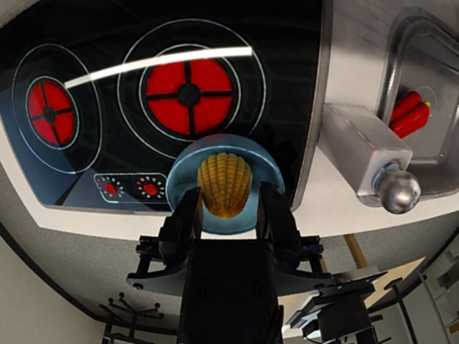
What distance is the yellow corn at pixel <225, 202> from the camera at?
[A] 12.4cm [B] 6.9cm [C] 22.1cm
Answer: A
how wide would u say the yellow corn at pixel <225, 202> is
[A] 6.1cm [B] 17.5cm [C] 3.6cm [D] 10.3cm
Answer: C
